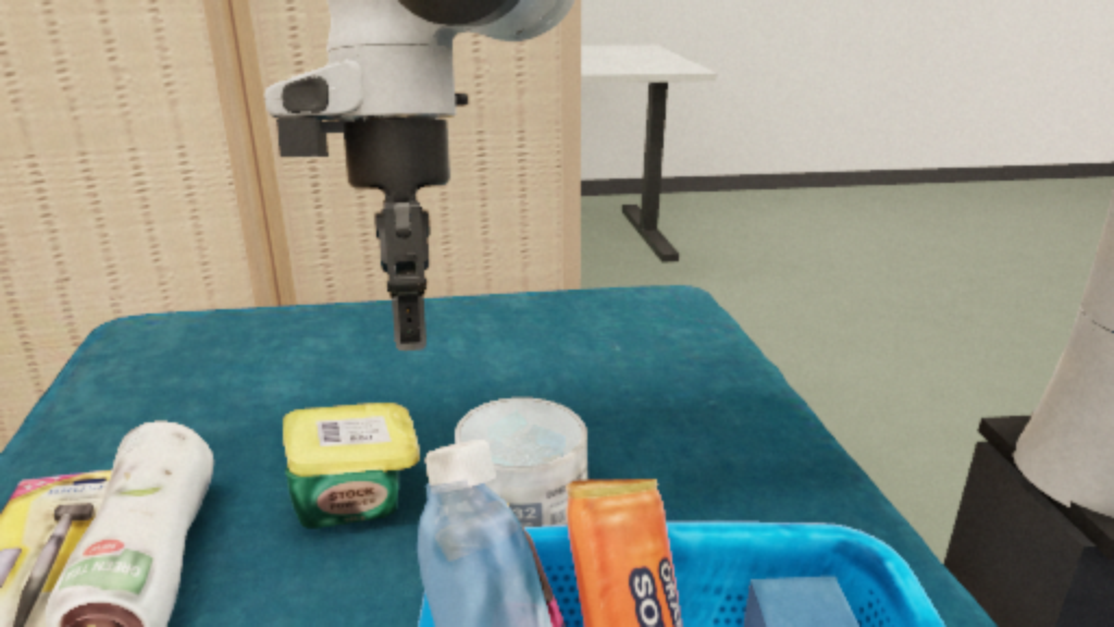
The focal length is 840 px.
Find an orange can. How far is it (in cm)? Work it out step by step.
Location: (614, 593)
Endpoints: (574, 562), (669, 546)
Apparent size = √((669 - 574)² + (562 - 546)²) = 96 px
Actual size ≈ 5.2 cm
Distance from the camera = focal length × actual size / apparent size = 840 × 5.2 / 96 = 45.5 cm
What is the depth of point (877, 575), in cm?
48.4
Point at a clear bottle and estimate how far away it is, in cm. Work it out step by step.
Location: (473, 567)
Endpoints: (420, 572), (528, 545)
Apparent size = √((528 - 420)² + (572 - 545)²) = 111 px
Actual size ≈ 5.3 cm
Distance from the camera = focal length × actual size / apparent size = 840 × 5.3 / 111 = 40.1 cm
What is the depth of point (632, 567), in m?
0.44
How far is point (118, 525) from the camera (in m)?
0.52
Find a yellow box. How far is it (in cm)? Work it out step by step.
Location: (331, 475)
Endpoints: (285, 470), (419, 459)
Apparent size = √((419 - 285)² + (470 - 459)²) = 134 px
Actual size ≈ 9.5 cm
Distance from the camera = focal length × actual size / apparent size = 840 × 9.5 / 134 = 59.6 cm
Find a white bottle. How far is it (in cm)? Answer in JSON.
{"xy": [166, 469], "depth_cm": 58.6}
